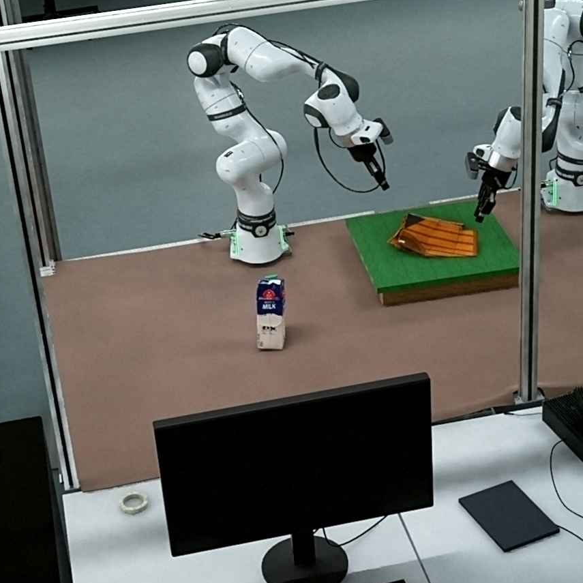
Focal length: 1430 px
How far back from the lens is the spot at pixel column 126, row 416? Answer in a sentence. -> It's about 3.83 metres away.
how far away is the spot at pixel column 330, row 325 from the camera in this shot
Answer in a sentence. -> I'd say 4.16 metres.
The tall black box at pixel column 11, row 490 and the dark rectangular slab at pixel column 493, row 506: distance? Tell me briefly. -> Approximately 1.27 metres.
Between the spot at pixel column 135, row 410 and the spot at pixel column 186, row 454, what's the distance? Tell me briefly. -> Estimated: 0.87 metres.
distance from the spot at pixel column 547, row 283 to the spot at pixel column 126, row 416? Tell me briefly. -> roughly 1.34 metres
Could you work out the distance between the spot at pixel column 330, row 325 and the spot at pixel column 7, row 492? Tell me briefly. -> About 1.05 metres apart.
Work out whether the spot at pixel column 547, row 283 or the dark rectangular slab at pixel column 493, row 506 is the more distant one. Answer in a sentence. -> The more distant is the spot at pixel column 547, row 283.
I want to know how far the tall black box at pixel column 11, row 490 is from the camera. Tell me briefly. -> Around 3.75 metres.
